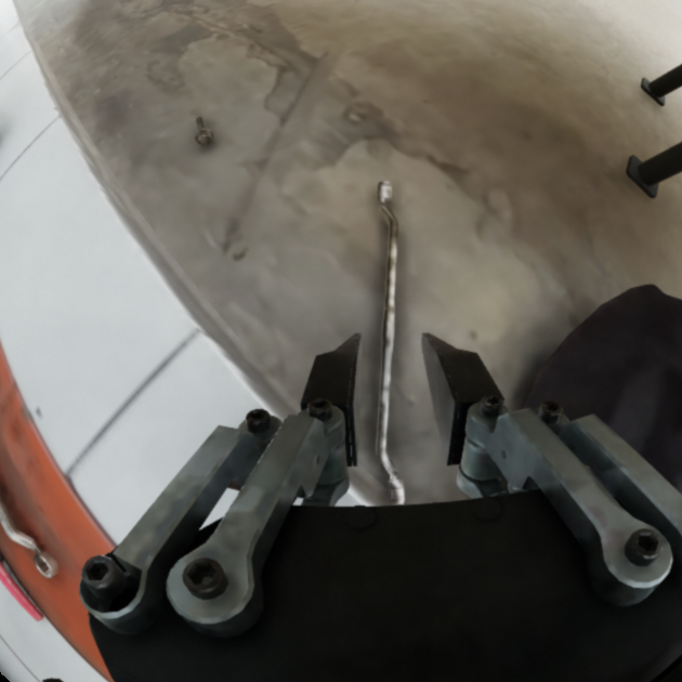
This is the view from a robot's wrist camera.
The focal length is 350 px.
How far apart are the spot at pixel (372,158) and the spot at pixel (578,446) in real space, point to point?
A) 19 cm
B) 34 cm
C) 6 cm
D) 11 cm
Answer:
A)
How far apart are the silver double ring spanner at pixel (382,410) and the silver ring wrench at pixel (53,565) in real space, point to point?
A) 19 cm
B) 10 cm
Answer:
A)
How far apart are the spot at pixel (128,127) and the spot at pixel (420,376) in real space, point to point?
A) 16 cm
B) 10 cm
C) 26 cm
Answer:
C)
How far apart are the spot at pixel (234,198) and the spot at pixel (419,25) in real space, point to point?
A) 47 cm
B) 23 cm
Answer:
B)
How far off is the silver double ring spanner at pixel (382,410) from whoever took this picture?
A) 28 cm
B) 50 cm
C) 16 cm
Answer:
C)
What distance separates the silver ring wrench at pixel (53,565) from the camera?
A) 11 cm
B) 6 cm
Answer:
A)
Which of the spot at pixel (234,198) and the spot at pixel (578,446) is at the front, depth-wise?
A) the spot at pixel (578,446)
B) the spot at pixel (234,198)
Answer:
A)
The spot at pixel (372,158) is less than 30 cm from camera, true?
A) No
B) Yes
Answer:
B)
